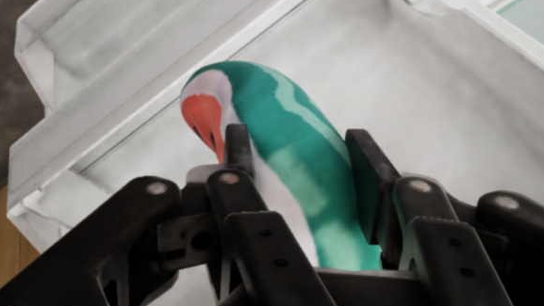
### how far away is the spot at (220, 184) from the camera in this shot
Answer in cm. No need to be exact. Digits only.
12

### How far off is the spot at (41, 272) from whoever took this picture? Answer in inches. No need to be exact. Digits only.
3

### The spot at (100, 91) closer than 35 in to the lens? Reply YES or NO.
YES

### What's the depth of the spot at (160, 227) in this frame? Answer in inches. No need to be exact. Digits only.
5

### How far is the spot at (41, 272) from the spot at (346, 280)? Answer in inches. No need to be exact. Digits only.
2

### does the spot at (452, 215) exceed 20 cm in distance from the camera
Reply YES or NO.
NO

